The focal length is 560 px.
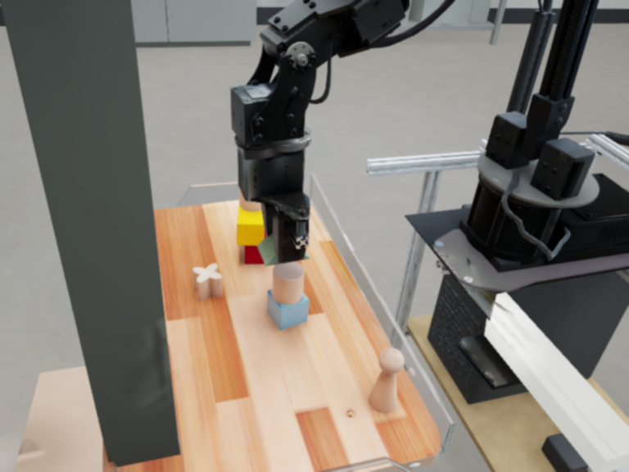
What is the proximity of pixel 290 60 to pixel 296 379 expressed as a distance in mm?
269

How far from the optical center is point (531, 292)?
2.644 feet

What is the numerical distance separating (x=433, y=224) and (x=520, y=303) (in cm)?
24.4

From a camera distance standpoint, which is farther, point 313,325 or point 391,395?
point 313,325

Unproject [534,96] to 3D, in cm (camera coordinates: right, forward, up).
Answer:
(20.7, 52.8, 13.2)

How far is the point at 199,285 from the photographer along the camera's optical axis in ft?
1.796

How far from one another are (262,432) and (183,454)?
62 mm

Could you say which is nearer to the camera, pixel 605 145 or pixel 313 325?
pixel 313 325

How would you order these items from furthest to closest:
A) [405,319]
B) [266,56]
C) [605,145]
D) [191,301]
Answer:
[405,319] > [605,145] > [191,301] > [266,56]

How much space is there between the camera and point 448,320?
0.963 metres

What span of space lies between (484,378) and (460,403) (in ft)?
1.444

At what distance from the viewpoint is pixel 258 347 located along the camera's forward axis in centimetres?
51.4

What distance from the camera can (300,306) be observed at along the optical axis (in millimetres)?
529

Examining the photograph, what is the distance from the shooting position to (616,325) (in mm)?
923

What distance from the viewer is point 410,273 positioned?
1.002m

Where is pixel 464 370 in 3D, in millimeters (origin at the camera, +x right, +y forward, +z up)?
(249, 930, -224)

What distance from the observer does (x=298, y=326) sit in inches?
21.29
